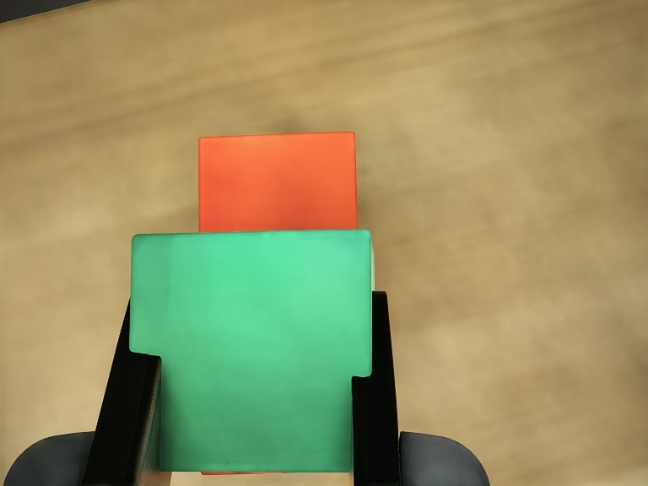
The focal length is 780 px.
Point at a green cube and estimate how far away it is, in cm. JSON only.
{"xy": [205, 299], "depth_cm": 11.8}
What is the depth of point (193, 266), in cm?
11.8
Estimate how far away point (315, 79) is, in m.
0.240
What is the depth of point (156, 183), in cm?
23.7
